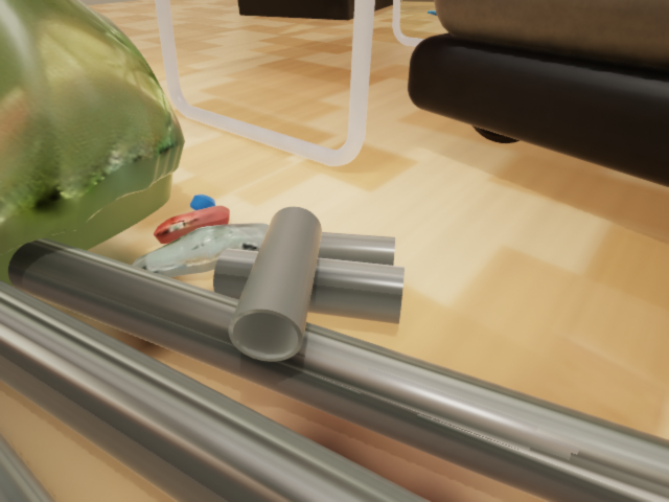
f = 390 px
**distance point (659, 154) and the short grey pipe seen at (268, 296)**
27.0 cm

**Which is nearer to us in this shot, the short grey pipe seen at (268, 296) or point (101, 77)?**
the short grey pipe seen at (268, 296)

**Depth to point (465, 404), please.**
14.5 cm

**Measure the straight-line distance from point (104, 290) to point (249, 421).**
11.6 cm

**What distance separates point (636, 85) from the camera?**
25.2 cm

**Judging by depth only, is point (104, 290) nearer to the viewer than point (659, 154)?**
yep

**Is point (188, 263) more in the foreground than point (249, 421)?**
nope

